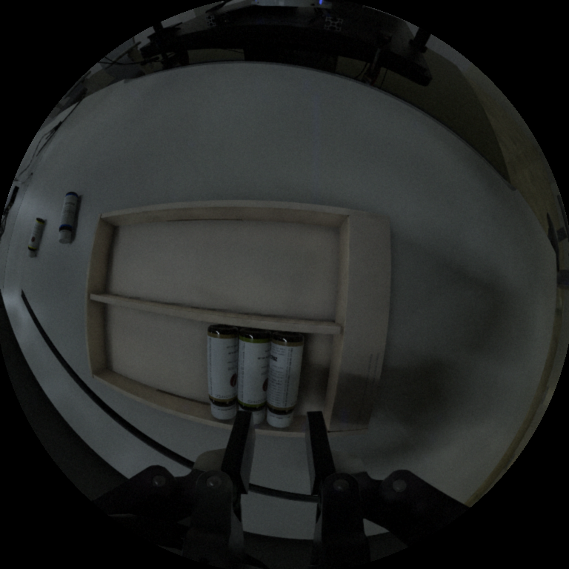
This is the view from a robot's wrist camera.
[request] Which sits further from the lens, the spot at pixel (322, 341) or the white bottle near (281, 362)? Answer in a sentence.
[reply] Of the pair the white bottle near (281, 362) and the spot at pixel (322, 341), the one farther out is the spot at pixel (322, 341).
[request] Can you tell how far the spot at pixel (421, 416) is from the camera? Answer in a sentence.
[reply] Relative to the camera, the spot at pixel (421, 416) sits at a depth of 0.154 meters.
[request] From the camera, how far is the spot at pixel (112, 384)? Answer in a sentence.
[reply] The spot at pixel (112, 384) lies at roughly 0.131 meters from the camera.
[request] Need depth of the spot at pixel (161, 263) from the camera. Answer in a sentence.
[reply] The spot at pixel (161, 263) appears at a camera distance of 0.162 meters.
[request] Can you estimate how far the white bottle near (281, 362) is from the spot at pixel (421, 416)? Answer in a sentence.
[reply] Measured point to point, the spot at pixel (421, 416) and the white bottle near (281, 362) are 0.184 meters apart.
